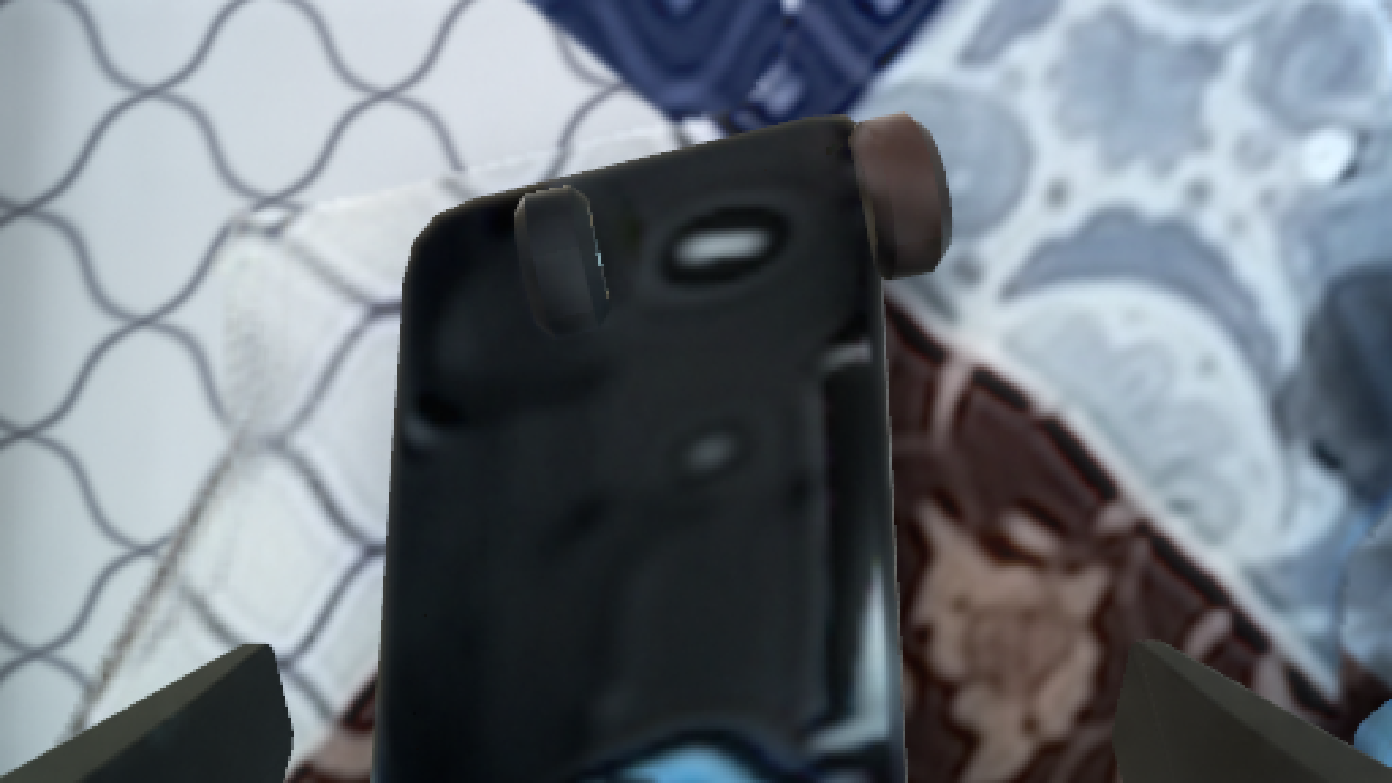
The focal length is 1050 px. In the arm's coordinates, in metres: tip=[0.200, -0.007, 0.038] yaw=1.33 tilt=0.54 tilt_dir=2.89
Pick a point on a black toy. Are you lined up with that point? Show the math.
Black toy: at (719, 384)
Going straight down, the gripper lands at: (700, 650)
Gap right in the picture ~ 0.003 m
Gap up in the picture ~ 0.034 m
Picture right, in the arm's axes = (cos(yaw), sin(yaw)) = (cos(1.33), sin(1.33)) = (0.238, 0.971)
Picture up, in the arm's axes = (-sin(yaw), cos(yaw)) = (-0.971, 0.238)
Move = gap right * picture right + gap up * picture up = 0.003 * (0.238, 0.971) + 0.034 * (-0.971, 0.238) = (-0.032, 0.011) m
New position = tip + move = (0.200, -0.007) + (-0.032, 0.011) = (0.168, 0.004) m
Distance to move = sqrt((-0.032)**2 + 0.011**2) = 0.034 m
Lined up (within 0.02 m)? 0.034 >= 0.02, so no
